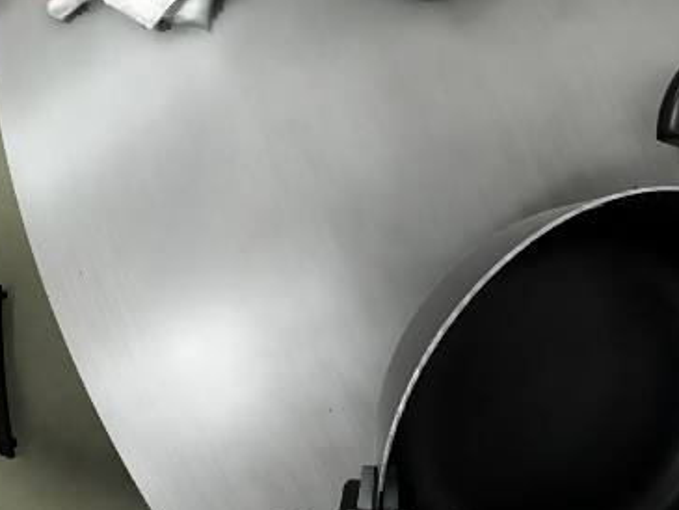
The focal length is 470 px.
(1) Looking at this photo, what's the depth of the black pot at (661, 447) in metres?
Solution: 0.245 meters
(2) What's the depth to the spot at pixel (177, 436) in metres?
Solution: 0.300 meters
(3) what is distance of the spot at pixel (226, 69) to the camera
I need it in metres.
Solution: 0.292 meters
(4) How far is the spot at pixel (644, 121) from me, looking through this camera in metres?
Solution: 0.261 meters
